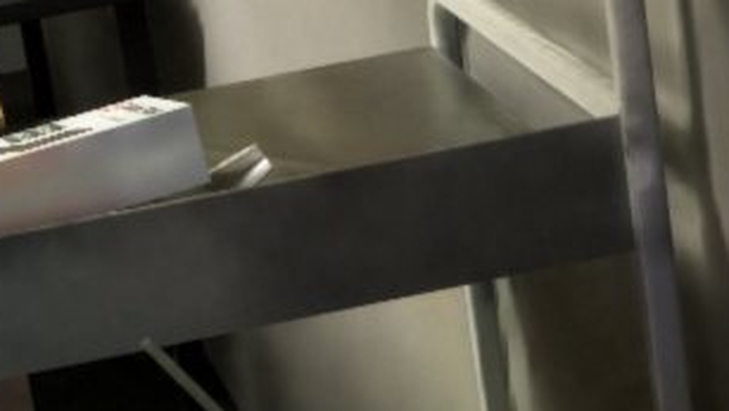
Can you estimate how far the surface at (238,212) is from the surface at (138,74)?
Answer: about 1.96 m
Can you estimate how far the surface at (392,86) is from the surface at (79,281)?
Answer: about 0.52 m
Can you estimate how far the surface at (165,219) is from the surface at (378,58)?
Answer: about 0.59 m
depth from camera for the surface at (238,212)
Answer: about 1.61 m
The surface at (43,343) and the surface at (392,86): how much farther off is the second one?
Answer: about 0.46 m
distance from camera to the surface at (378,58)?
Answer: about 2.16 m
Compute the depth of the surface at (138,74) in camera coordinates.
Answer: about 3.55 m
